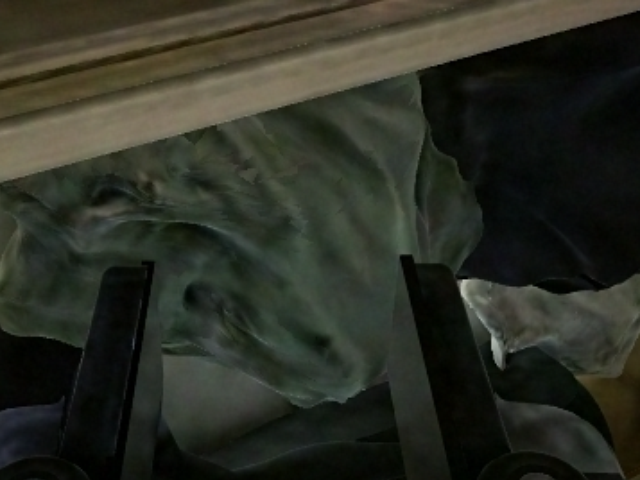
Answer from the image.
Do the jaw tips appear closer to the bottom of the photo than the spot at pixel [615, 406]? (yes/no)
No.
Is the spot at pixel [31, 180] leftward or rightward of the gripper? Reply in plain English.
To grasp the spot at pixel [31, 180], the jaws have to slide left.
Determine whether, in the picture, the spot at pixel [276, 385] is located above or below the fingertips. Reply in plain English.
The spot at pixel [276, 385] appears below the fingertips in the picture.
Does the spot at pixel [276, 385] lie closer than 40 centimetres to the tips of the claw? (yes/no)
yes
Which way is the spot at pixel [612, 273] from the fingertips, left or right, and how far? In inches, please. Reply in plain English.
The TCP must translate sideways to align with the spot at pixel [612, 273], by 6.8 inches right.
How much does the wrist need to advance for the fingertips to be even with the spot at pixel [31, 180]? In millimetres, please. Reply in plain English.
The fingertips would draw level with the spot at pixel [31, 180] after a forward move of 226 millimetres.
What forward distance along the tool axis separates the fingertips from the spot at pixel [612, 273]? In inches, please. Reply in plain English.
Measured along the approach axis, the fingertips are short of the spot at pixel [612, 273] by 10.4 inches.
